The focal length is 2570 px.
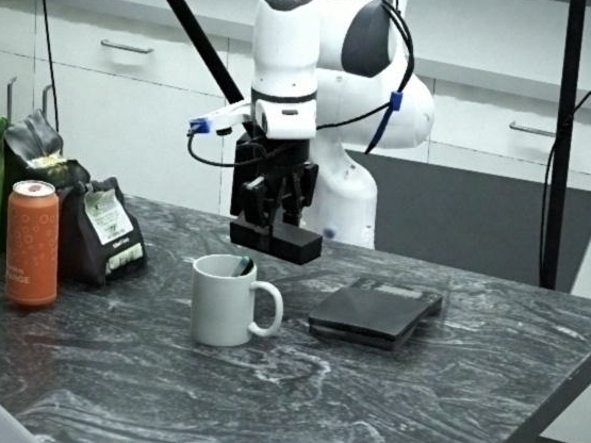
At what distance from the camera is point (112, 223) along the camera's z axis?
11.371 ft

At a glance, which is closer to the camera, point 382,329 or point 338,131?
point 382,329

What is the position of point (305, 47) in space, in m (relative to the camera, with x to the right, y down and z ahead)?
(0.012, -0.227, 3.349)

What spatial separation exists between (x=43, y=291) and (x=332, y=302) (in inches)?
14.86

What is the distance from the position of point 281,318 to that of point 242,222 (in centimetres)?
26.7

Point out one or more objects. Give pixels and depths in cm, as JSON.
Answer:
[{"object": "white cup", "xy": [214, 307], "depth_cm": 325.0}, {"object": "black kitchen scale", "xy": [360, 310], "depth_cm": 334.2}, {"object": "black rectangular block", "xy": [306, 247], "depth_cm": 344.0}, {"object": "black snack bag", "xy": [99, 235], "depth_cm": 343.6}, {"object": "orange can", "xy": [27, 262], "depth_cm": 331.8}]

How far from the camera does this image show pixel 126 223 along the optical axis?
3.490 meters

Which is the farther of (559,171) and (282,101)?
(559,171)

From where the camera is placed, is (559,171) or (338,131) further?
(559,171)

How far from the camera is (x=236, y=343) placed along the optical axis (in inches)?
128.88

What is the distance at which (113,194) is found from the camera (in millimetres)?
3482

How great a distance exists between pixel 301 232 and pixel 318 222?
273 millimetres

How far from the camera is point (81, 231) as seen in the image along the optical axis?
341.1 centimetres

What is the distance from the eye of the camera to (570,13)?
12.922 ft

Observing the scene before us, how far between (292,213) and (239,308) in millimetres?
274

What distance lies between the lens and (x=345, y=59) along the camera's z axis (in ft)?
11.203

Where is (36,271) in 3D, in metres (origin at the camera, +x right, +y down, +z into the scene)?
(-0.335, 0.064, 3.323)

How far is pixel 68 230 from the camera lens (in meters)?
3.419
